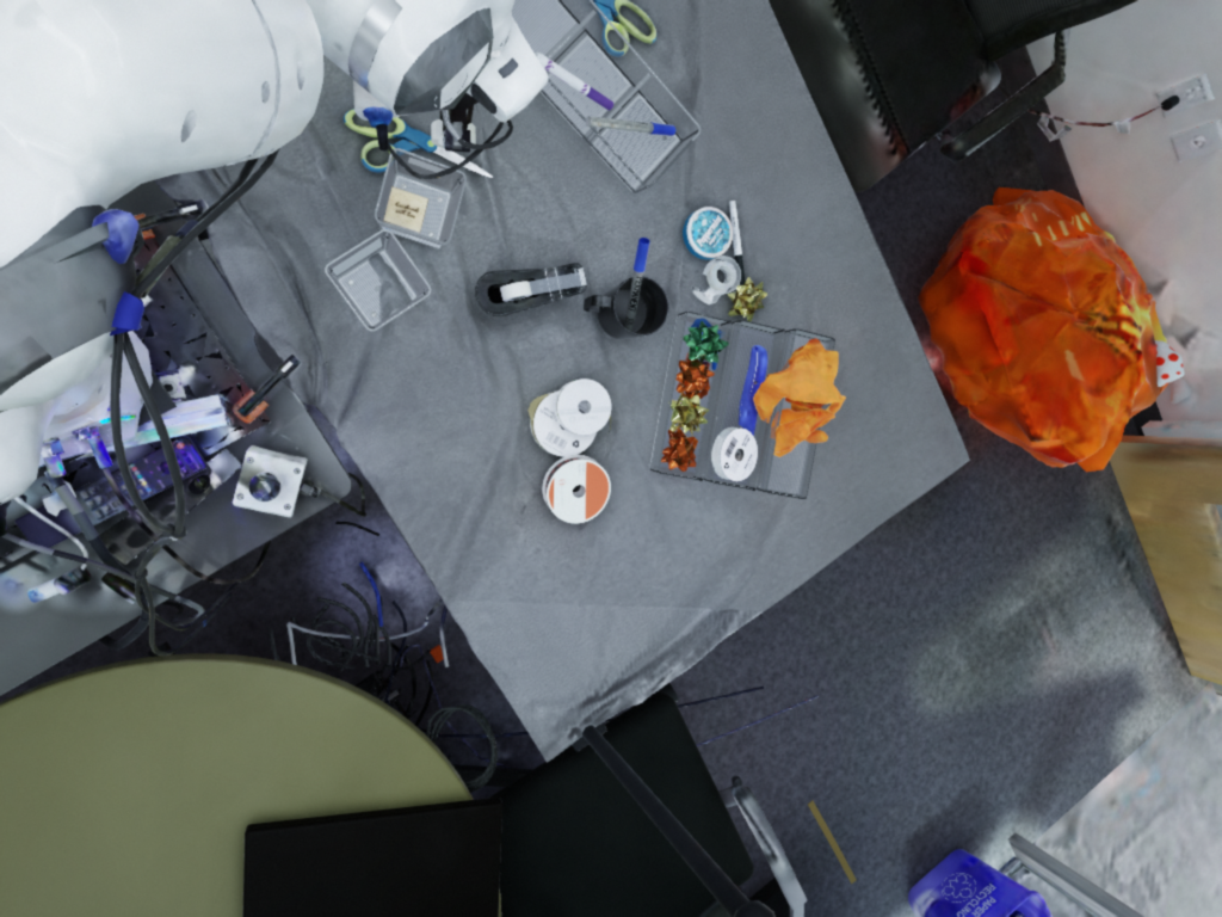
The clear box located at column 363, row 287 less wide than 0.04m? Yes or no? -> no
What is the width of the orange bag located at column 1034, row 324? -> ~0.649m
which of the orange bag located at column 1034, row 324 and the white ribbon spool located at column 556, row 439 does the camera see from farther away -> the orange bag
